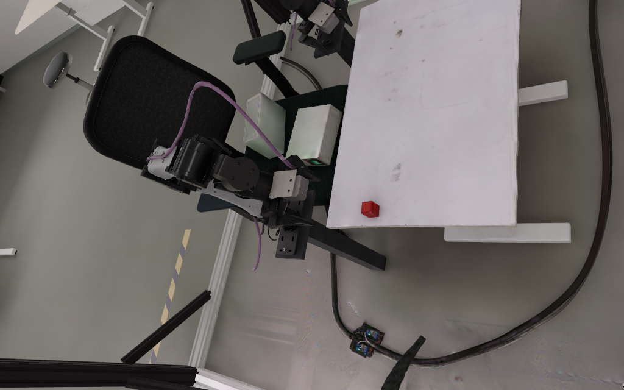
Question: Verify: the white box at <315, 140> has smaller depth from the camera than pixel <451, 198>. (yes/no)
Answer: no

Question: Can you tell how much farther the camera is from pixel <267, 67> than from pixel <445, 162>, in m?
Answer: 0.51 metres

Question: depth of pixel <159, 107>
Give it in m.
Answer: 1.54 metres

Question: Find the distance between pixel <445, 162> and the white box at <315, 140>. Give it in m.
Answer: 0.49 metres

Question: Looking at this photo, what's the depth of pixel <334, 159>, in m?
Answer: 1.44 metres

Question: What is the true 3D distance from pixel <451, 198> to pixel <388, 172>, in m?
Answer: 0.19 metres

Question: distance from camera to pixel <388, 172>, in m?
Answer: 1.14 metres

